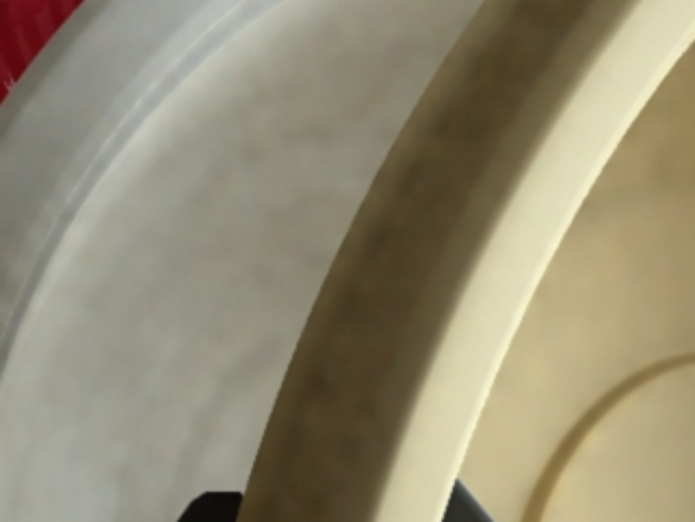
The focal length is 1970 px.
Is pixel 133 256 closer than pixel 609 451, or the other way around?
pixel 609 451

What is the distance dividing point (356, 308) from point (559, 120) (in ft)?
0.046

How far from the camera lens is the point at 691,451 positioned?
0.175 m

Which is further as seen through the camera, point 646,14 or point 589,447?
point 589,447

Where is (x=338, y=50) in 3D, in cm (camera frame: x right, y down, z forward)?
(-0.1, -2.2, 21.0)

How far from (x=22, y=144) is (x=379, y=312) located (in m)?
0.066

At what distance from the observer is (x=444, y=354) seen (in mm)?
99

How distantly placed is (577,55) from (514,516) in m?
0.071

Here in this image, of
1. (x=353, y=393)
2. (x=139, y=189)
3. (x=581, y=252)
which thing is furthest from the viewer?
(x=139, y=189)

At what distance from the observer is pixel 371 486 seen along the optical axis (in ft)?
0.321

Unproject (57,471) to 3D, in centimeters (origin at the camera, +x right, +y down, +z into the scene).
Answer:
(-3.2, 2.3, 21.5)

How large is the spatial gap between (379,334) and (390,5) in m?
0.109

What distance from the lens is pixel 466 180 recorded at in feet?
0.330

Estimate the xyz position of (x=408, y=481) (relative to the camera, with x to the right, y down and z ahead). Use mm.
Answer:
(3, 11, 98)

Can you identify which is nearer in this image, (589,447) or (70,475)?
(589,447)

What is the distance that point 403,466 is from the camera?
0.322ft

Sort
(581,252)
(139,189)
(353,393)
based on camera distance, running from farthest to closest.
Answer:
(139,189), (581,252), (353,393)

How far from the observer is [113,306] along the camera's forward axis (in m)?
0.216

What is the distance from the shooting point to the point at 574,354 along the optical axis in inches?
6.59

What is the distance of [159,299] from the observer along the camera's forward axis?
8.74 inches

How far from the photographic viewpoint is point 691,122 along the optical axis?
0.170 metres

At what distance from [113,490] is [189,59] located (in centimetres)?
6.7

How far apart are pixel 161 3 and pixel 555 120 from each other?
0.069 meters
